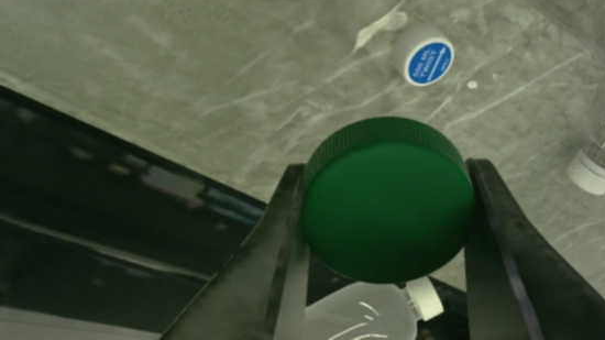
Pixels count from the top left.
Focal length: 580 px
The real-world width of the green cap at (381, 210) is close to 37 mm.
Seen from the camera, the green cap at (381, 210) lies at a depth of 126 mm.
